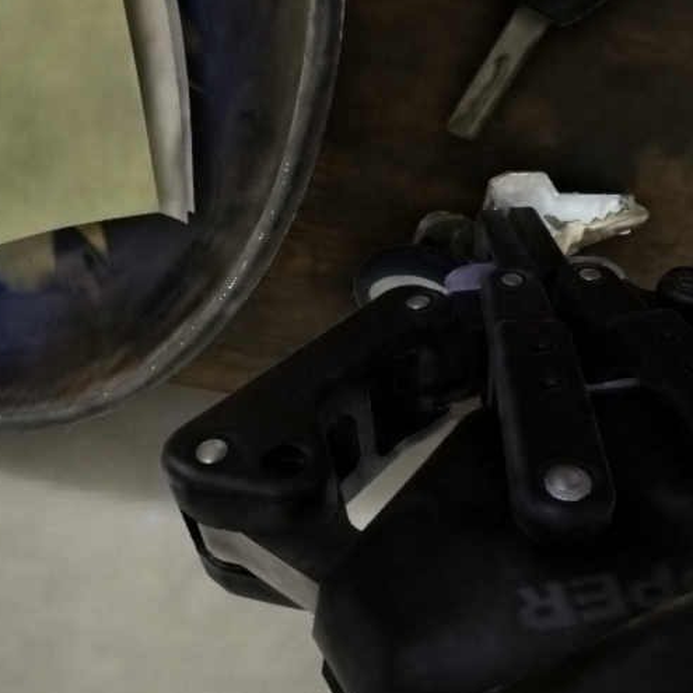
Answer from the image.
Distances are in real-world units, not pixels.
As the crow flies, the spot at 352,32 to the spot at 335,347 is 95 millimeters.
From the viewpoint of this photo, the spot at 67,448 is 231 millimeters away.
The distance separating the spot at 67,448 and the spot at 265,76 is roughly 168 millimeters.
